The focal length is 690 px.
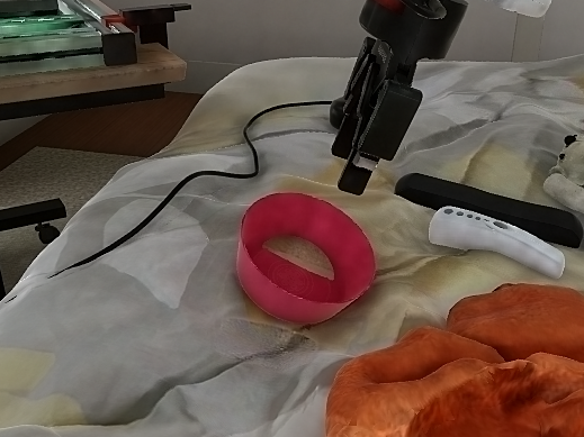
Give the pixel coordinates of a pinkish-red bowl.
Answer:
[280,285]

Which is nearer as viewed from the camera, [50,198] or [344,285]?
[344,285]

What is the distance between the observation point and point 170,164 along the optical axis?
0.78 metres

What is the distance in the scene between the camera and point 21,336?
0.54m

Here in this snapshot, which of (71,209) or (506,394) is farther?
(71,209)

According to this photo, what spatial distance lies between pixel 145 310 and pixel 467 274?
275 mm

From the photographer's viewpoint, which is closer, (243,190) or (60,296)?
(60,296)

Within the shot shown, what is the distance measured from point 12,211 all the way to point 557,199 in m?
1.57

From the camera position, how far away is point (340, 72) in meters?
1.19

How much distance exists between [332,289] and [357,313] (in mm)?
50

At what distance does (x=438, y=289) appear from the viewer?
1.973ft

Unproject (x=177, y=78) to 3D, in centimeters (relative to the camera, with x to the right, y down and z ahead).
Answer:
(-14.5, -18.1, 91.3)

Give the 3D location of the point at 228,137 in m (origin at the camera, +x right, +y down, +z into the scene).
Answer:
(-0.080, -0.106, 0.918)

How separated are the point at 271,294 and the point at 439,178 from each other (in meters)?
0.35

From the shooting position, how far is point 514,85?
3.619 ft

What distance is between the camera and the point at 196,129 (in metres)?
0.96

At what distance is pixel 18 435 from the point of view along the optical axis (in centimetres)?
40.6

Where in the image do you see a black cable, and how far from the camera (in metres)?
(141, 226), 0.642 metres

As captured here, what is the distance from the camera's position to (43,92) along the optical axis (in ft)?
2.76

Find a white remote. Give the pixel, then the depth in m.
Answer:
[524, 251], 0.627 m
